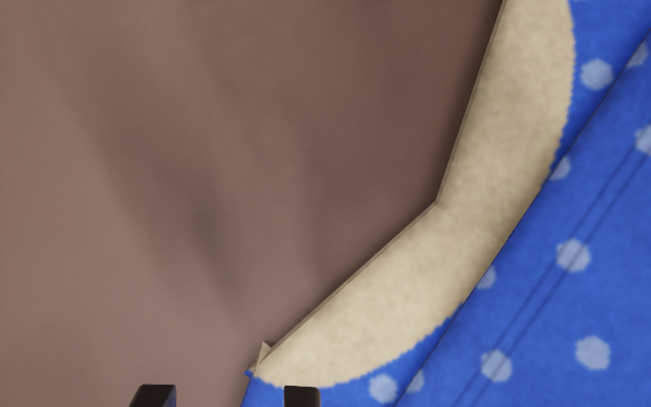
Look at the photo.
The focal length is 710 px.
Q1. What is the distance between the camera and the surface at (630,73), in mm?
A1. I'd estimate 190 millimetres.

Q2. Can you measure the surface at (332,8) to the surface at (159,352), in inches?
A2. Just about 4.7 inches.

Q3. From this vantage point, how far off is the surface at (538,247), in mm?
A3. It's 194 millimetres away.

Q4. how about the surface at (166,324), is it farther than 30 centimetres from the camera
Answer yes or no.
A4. no

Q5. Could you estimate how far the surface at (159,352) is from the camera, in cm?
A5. It's roughly 22.3 centimetres from the lens.

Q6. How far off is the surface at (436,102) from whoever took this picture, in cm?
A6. Its depth is about 20.8 centimetres.

